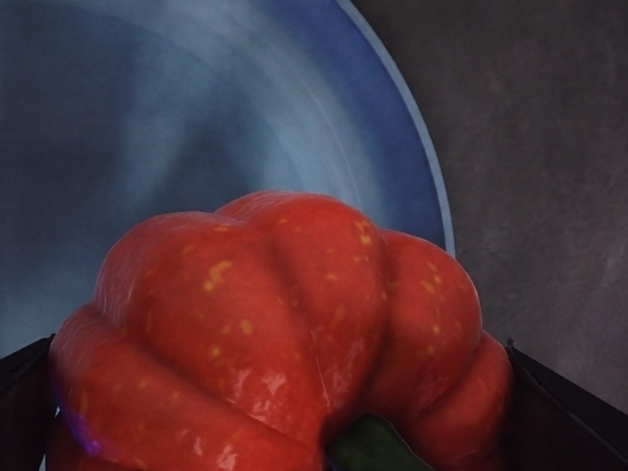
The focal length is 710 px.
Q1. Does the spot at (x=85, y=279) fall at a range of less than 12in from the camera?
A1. yes

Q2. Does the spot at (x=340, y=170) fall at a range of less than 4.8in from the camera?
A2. no

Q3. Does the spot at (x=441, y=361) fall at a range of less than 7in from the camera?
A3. yes

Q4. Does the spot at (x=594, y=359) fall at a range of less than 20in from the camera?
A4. yes

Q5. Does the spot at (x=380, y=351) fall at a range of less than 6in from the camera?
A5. yes

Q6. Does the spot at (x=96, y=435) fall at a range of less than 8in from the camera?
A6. yes

